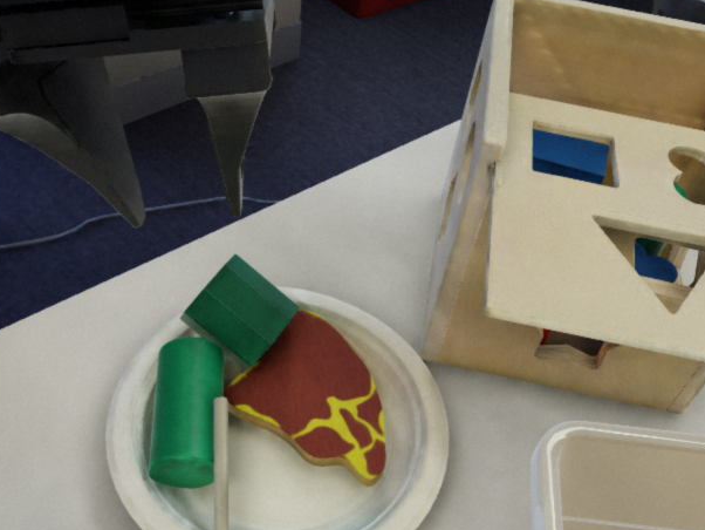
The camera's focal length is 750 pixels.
Operator: i need the depth for the wooden stick near (223, 470)
[A] 11.9 inches
[B] 18.2 inches
Robot: [A]
Operator: How much distance separates the camera from the green eight-sided block near (253, 308)?
[A] 1.8 inches
[B] 3.5 inches
[C] 6.9 inches
[D] 13.4 inches
Robot: [D]
Operator: Could you check if the spot at (253, 28) is closer to the camera than 10 inches?
[A] No
[B] Yes
Robot: [B]
Operator: Of the two, the green cylindrical block near (198, 365) and the spot at (676, 54), which one is farther back?
[A] the green cylindrical block near (198, 365)
[B] the spot at (676, 54)
Robot: [B]
Operator: Compute the depth of the toy steak near (313, 399) in camera coordinates.
[A] 8.1 inches
[B] 13.6 inches
Robot: [B]
Operator: Between the spot at (377, 61) and the spot at (226, 348), which is at greater depth?
[A] the spot at (226, 348)
[B] the spot at (377, 61)
Robot: [B]
